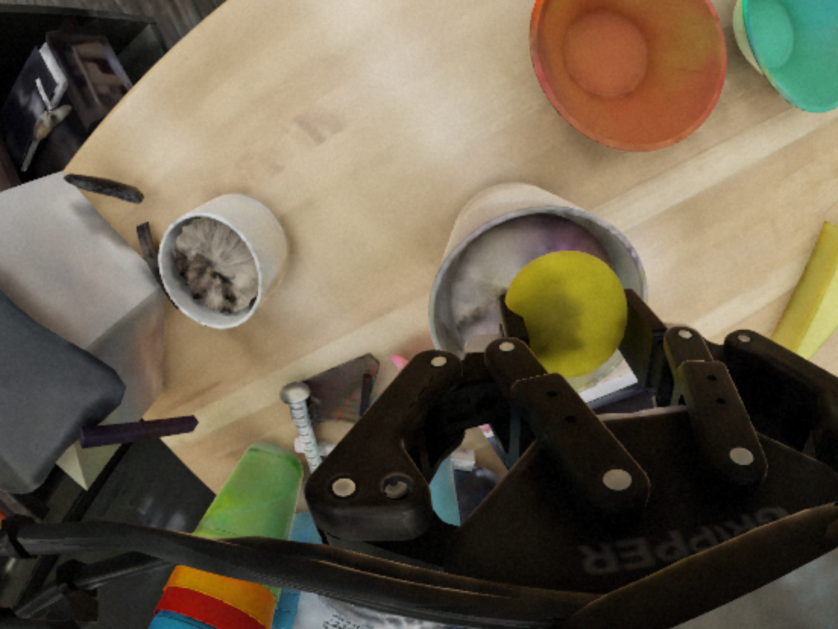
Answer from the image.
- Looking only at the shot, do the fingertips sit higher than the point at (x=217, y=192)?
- No.
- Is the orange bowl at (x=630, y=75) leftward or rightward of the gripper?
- The orange bowl at (x=630, y=75)? right.
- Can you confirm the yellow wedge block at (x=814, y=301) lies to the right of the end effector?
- Yes.
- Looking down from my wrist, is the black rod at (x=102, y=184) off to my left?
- Yes.
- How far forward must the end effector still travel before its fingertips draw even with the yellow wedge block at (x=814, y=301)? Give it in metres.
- About 0.124 m.
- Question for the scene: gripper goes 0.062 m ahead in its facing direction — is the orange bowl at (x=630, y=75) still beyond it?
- Yes.
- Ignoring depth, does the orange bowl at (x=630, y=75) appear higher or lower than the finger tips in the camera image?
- In the camera image, the orange bowl at (x=630, y=75) appears higher than the finger tips.
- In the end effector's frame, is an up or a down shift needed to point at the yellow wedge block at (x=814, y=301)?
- The gripper should go down.
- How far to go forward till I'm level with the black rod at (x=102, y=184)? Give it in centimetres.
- 10.4 cm ahead.
